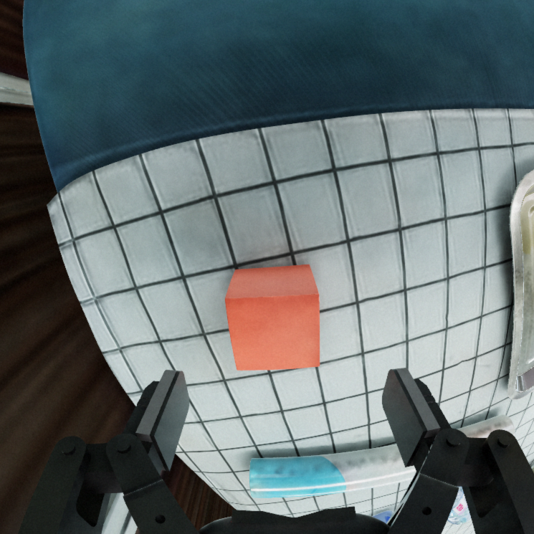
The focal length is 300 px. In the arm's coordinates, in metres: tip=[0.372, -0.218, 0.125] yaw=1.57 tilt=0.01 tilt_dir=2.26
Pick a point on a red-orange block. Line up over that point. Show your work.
Red-orange block: pixel (281, 330)
Where the gripper would land: (283, 330)
Offset right in the picture ≈ -0.001 m
Offset up in the picture ≈ 0.000 m
Picture right, in the arm's axes = (cos(yaw), sin(yaw)) = (cos(1.57), sin(1.57)) = (0.001, 1.000)
Picture up, in the arm's axes = (-sin(yaw), cos(yaw)) = (-1.000, 0.001)
Move = offset right · picture right + offset up · picture up = -0.001 · (0.001, 1.000) + 0.000 · (-1.000, 0.001) = (0.000, -0.001) m
New position = tip + move = (0.372, -0.218) + (0.000, -0.001) = (0.372, -0.219) m
Distance to move = √(0.000² + (-0.001)²) = 0.001 m
Lined up already (within 0.02 m)? 0.001 < 0.02, so yes
